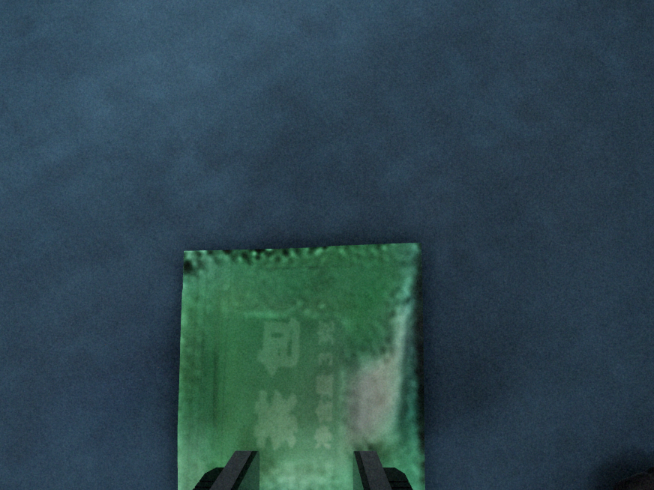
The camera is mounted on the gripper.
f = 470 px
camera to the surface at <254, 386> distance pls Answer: about 16.1 centimetres
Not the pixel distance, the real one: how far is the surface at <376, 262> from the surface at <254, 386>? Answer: about 6.1 centimetres
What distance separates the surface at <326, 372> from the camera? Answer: about 16.0 centimetres
